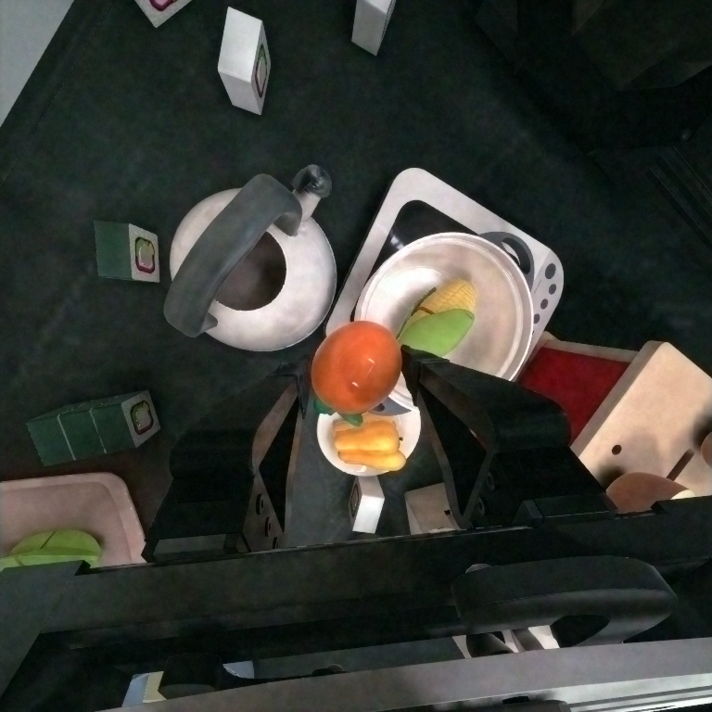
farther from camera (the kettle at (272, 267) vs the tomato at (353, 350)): kettle
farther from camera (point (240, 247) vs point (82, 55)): point (82, 55)
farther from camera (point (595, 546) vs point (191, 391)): point (191, 391)
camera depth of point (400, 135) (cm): 24.4
